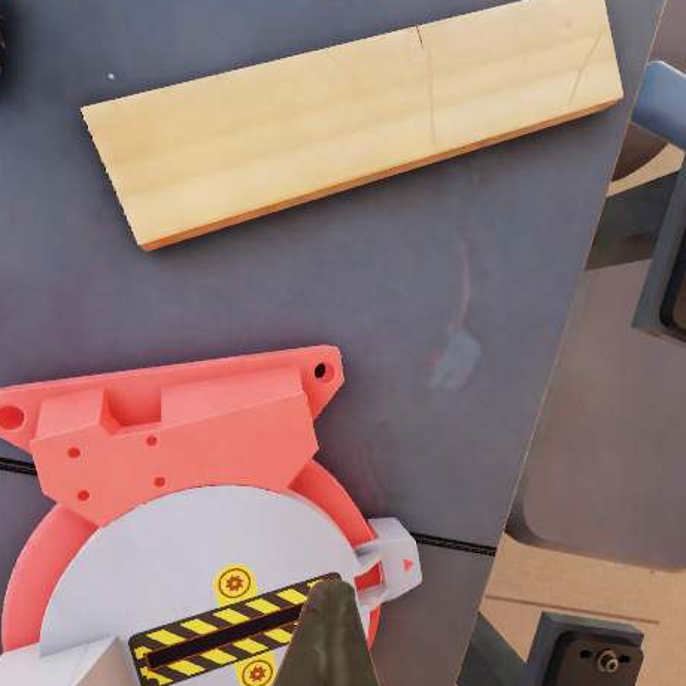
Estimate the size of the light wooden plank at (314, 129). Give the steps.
True size ≈ 28.4 cm
Opposite edges: (110, 180), (615, 55)
Apparent size = √((615 - 110)² + (180 - 55)²) = 520 px
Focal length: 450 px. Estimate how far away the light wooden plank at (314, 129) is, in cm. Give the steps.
Distance from the camera = focal length · true size / apparent size = 450 · 28.4 / 520 = 24.6 cm
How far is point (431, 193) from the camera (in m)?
0.26
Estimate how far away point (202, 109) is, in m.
0.21
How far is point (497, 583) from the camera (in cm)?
116.0
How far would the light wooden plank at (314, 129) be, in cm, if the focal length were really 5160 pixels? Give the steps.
Distance from the camera = focal length · true size / apparent size = 5160 · 28.4 / 520 = 281.8 cm
